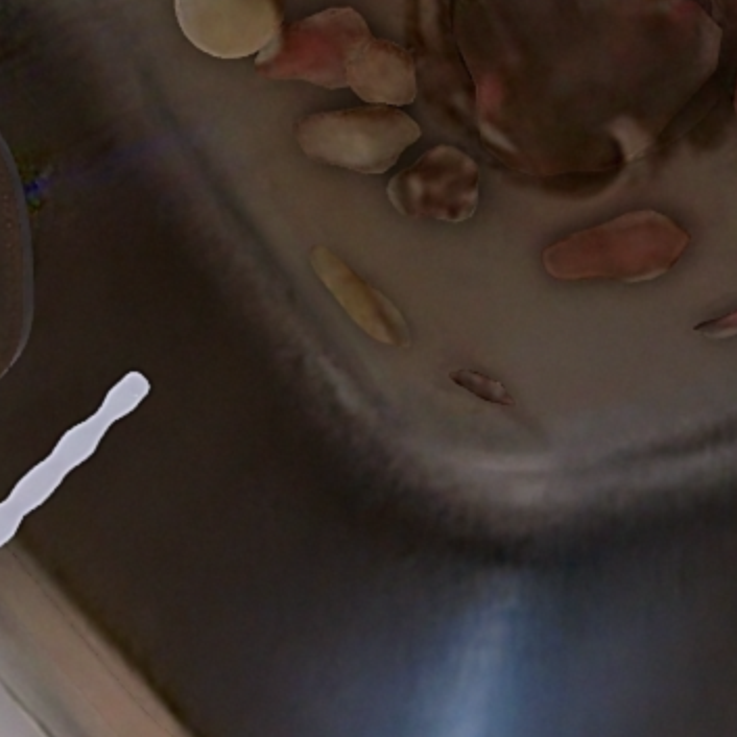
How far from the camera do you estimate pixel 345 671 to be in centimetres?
52.5

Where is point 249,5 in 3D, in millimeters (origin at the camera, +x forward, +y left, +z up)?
(520, 41, 125)

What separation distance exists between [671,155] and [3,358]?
0.303m

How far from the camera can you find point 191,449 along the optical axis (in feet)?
1.735

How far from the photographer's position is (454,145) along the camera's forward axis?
55.4 centimetres

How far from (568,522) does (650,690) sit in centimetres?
11.0

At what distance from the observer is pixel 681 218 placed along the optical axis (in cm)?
54.2

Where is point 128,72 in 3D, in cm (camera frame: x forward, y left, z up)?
(55.6, 8.8, 10.9)

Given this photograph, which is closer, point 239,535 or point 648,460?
point 239,535

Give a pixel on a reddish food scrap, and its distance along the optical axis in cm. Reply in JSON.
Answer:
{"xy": [652, 239], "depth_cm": 54.1}

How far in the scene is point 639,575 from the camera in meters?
0.520

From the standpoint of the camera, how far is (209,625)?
51.0 centimetres

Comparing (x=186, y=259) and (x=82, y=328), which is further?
(x=186, y=259)

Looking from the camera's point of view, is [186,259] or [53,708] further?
[186,259]

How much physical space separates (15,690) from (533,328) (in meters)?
0.237

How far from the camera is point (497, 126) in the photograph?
1.766 ft

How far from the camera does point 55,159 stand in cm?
51.6

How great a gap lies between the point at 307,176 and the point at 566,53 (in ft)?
0.375
